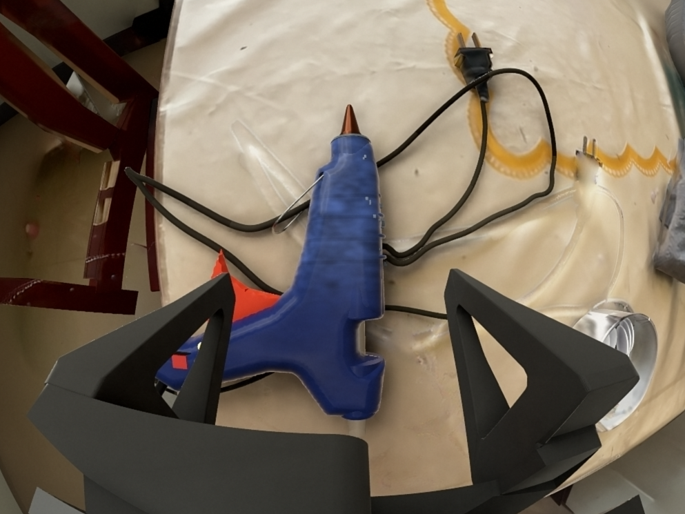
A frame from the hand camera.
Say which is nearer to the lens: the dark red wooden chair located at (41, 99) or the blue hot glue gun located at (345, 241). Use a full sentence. In the depth comparison of the dark red wooden chair located at (41, 99) and the blue hot glue gun located at (345, 241), the closer one is the blue hot glue gun.
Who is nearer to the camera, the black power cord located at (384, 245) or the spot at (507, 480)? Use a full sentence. Between the spot at (507, 480) and the black power cord located at (384, 245), the nearer to the camera turns out to be the spot at (507, 480).
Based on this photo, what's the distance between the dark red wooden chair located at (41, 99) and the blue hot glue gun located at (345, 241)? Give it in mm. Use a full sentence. The distance from the dark red wooden chair located at (41, 99) to the blue hot glue gun located at (345, 241) is 441mm.
